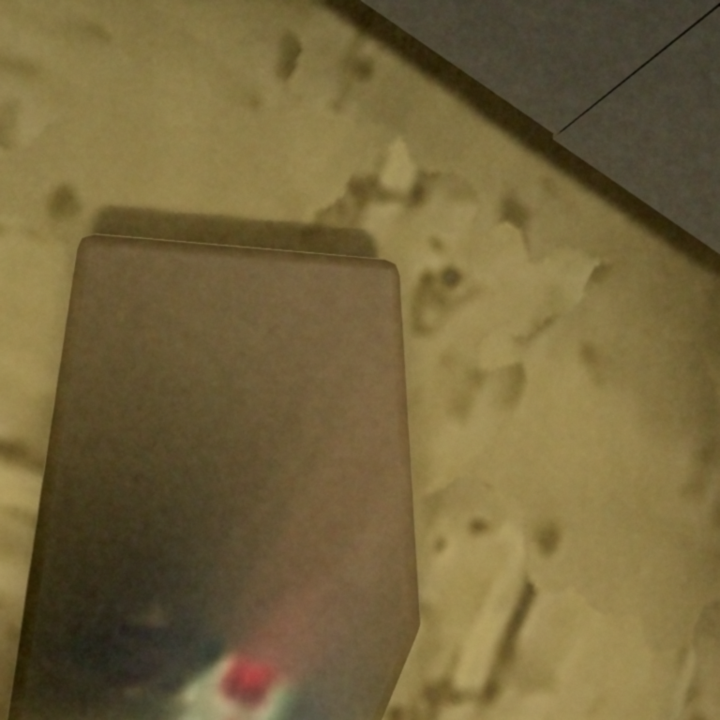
Q: What distance separates the flat angular box at (x=218, y=586) from the camera, in metres? Digits only.
A: 0.184
Q: How far do you reckon the spot at pixel (x=259, y=468) is from the spot at pixel (x=30, y=657), in metres? Digits only.
A: 0.076
Q: Calculate the distance from the flat angular box at (x=218, y=586) to the spot at pixel (x=65, y=551). I need it in metres. Digits only.
A: 0.042
Q: Tell me the distance between the camera and the spot at pixel (x=638, y=127). I need it in metres. Digits only.
A: 0.154
